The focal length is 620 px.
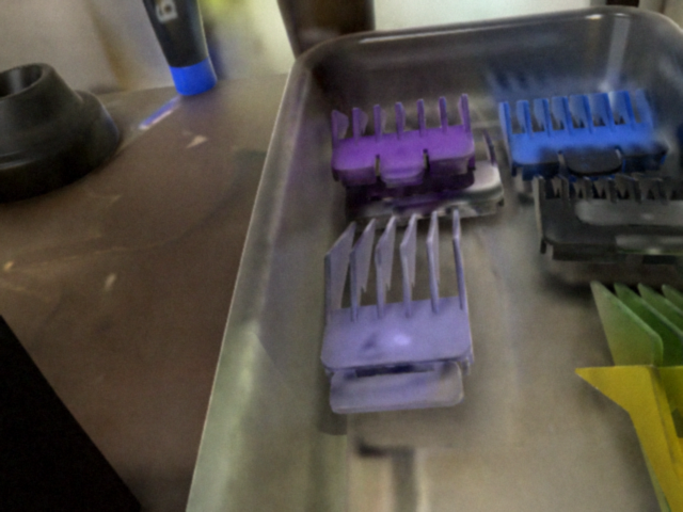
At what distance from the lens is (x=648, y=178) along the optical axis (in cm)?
20.0

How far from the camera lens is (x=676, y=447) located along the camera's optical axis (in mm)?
111

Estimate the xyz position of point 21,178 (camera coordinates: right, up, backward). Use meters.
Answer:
(-0.141, 0.034, -0.275)

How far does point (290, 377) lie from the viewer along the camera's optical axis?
15.1 cm

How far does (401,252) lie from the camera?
0.164 metres

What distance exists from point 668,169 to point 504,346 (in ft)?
0.289

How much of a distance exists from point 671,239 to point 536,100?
0.094 m

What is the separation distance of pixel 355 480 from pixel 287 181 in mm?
84

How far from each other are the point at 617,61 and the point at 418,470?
0.572 ft

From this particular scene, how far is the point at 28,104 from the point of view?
280 millimetres

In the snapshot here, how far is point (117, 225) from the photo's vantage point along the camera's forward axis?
25.5cm

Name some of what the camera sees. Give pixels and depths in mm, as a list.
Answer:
- lavender guide comb (402,340): 150 mm
- purple guide comb (447,153): 207 mm
- blue guide comb (597,143): 213 mm
- black squeeze tube (174,37): 317 mm
- black guide comb (630,234): 176 mm

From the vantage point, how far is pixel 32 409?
11.9cm

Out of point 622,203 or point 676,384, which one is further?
point 622,203

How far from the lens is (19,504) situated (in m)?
0.113

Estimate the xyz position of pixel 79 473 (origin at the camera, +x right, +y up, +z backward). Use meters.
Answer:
(-0.056, -0.046, -0.133)

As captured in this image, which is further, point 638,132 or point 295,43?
point 295,43

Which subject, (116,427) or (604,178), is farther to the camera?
(604,178)
